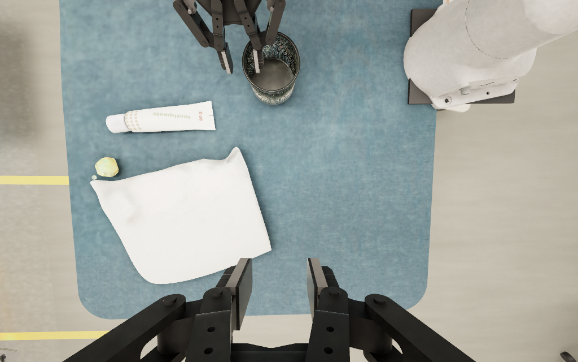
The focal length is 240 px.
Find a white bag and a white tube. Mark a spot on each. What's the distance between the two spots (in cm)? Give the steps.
White bag: at (158, 229), depth ≈ 45.7 cm
White tube: at (138, 121), depth ≈ 43.6 cm
Difference in the image plane ≈ 19.8 cm
Depth difference = 45.7 − 43.6 = 2.1 cm
Straight-line distance = √(difference in the image plane² + depth difference²) = √(19.8² + 2.1²) = 19.9 cm
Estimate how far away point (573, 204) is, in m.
1.260
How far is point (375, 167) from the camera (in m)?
0.484
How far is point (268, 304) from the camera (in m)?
0.508
